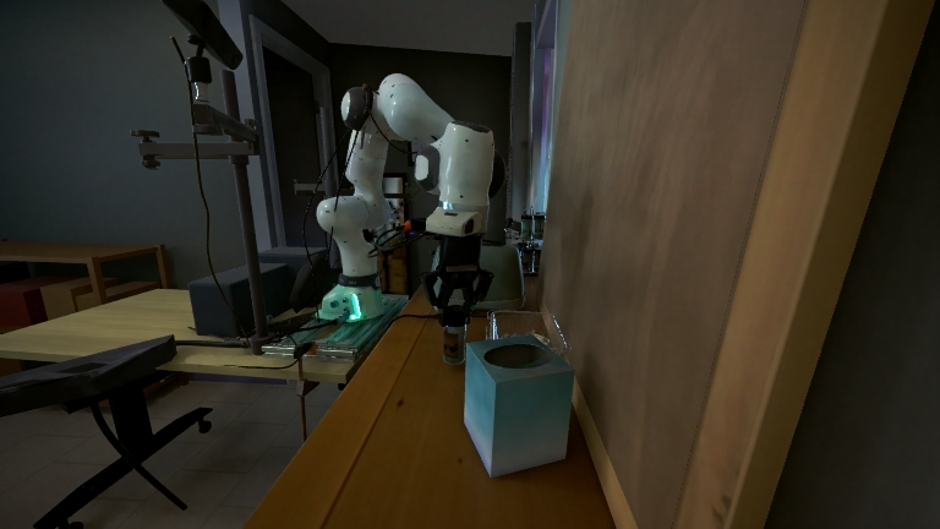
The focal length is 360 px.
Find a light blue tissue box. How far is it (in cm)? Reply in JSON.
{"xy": [519, 408], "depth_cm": 42.7}
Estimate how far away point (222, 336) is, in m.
1.122
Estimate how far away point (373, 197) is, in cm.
110.8
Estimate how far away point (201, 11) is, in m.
0.401
